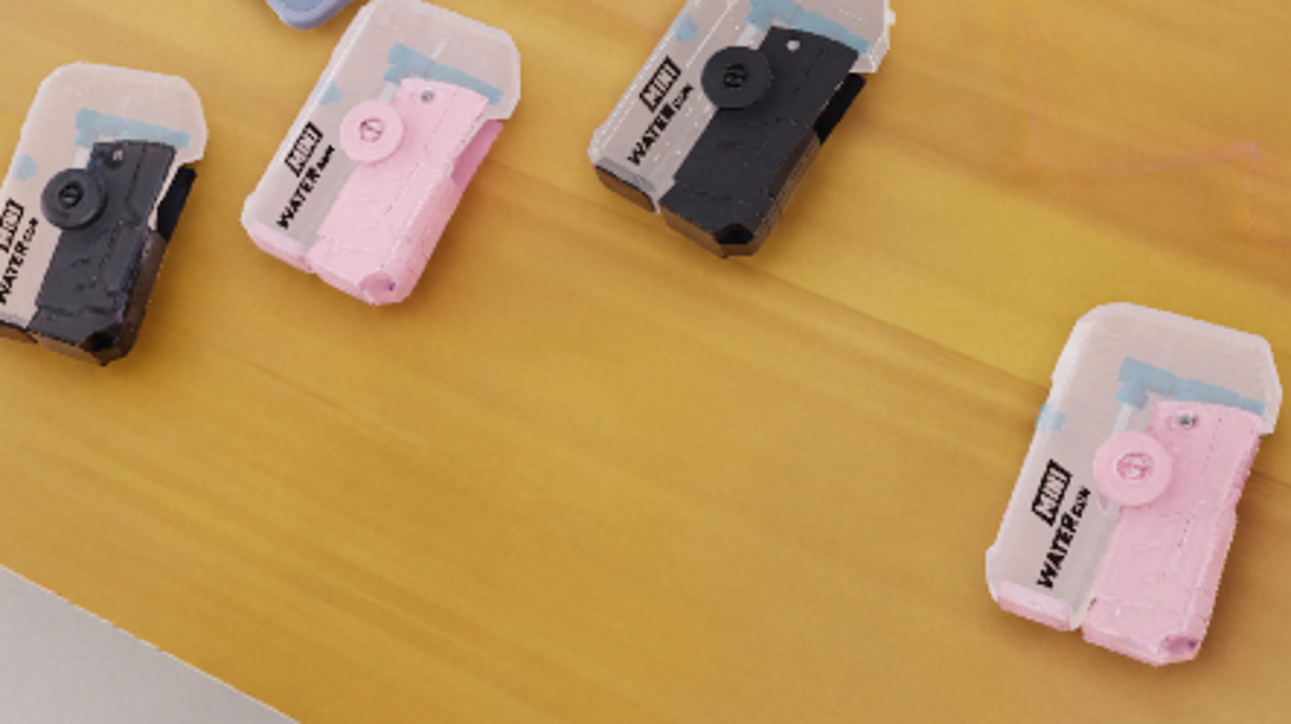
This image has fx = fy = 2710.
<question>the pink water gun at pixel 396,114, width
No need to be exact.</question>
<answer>I'd say 6 cm.</answer>
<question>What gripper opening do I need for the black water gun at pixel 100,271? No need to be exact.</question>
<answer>About 6 cm across.</answer>
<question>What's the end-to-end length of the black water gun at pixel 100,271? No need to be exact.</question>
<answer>Somewhere around 10 cm.</answer>
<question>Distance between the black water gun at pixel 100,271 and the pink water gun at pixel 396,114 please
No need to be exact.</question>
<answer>Roughly 11 cm.</answer>
